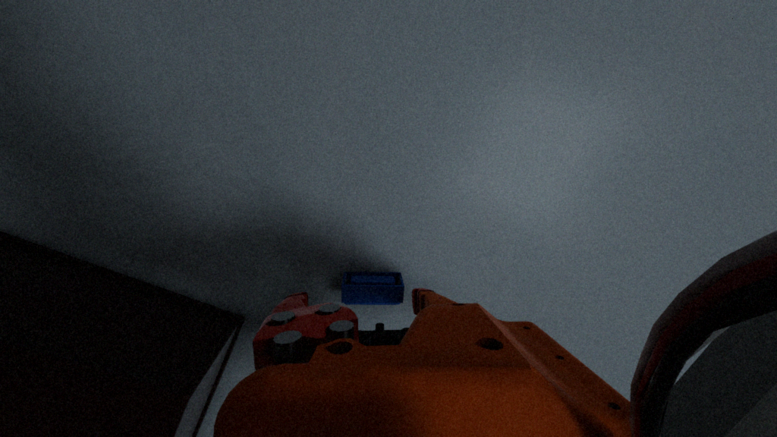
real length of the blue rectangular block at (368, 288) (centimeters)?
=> 3.2 cm
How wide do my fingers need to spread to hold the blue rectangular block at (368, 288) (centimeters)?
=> 1.8 cm
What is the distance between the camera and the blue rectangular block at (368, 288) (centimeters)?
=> 13.3 cm
